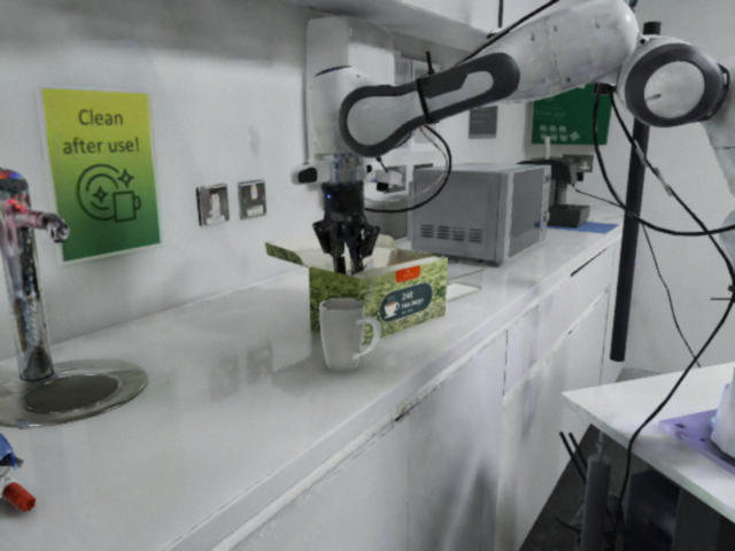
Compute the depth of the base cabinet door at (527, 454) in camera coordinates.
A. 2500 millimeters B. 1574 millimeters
B.
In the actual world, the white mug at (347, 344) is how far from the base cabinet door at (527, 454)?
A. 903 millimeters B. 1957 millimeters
A.
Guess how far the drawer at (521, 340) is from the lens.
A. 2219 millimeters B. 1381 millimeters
B.
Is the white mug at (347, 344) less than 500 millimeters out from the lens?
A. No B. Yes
A.
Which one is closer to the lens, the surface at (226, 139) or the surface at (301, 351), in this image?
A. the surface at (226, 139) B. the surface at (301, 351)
B.
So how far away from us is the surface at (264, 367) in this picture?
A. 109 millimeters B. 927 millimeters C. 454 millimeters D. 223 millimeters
B.
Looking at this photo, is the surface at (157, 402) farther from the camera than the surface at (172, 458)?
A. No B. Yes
B.
